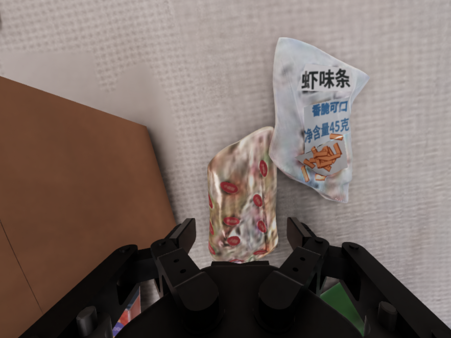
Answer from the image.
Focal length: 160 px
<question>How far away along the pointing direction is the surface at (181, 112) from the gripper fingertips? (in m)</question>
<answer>Roughly 0.058 m.</answer>
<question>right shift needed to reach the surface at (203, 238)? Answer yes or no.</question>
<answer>No.</answer>
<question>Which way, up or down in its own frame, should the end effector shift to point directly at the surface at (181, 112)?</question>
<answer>Up.</answer>
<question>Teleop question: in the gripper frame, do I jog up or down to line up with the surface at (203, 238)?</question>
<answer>Down.</answer>
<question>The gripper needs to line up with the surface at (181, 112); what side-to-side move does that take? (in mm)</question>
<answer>74 mm left.</answer>
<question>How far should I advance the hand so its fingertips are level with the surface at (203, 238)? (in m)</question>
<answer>Roughly 0.060 m.</answer>
